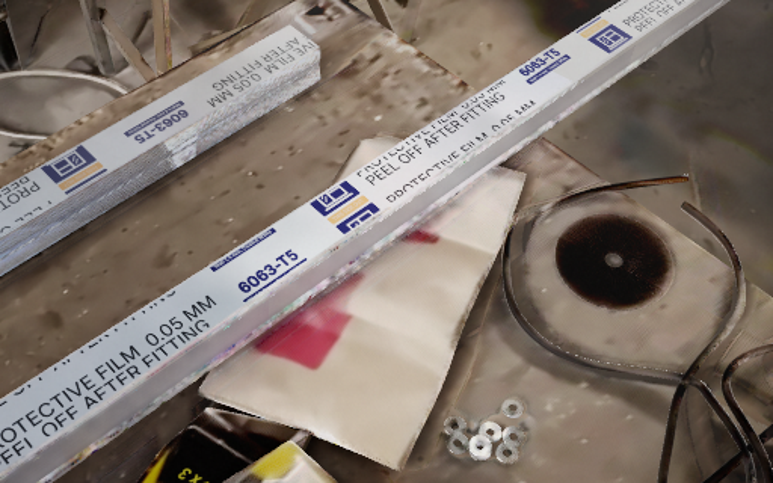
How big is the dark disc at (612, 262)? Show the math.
True size ~ 10.3 cm
Edges: (555, 262), (671, 262)
Size in the image = 671 - 555 = 116 px
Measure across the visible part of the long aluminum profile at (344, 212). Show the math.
True size ~ 6.8 cm
Edges: (329, 188), (372, 253)
Size in the image = sqrt((372 - 329)**2 + (253 - 188)**2) = 78 px
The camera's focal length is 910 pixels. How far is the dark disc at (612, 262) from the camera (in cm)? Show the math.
Distance from the camera = focal length * true size / size in the image = 910 * 10.3 / 116 = 80.8 cm
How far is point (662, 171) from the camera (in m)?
2.010
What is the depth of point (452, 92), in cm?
93.5
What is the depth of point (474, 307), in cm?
78.0
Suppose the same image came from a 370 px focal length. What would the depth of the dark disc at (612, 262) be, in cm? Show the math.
Distance from the camera = focal length * true size / size in the image = 370 * 10.3 / 116 = 32.9 cm
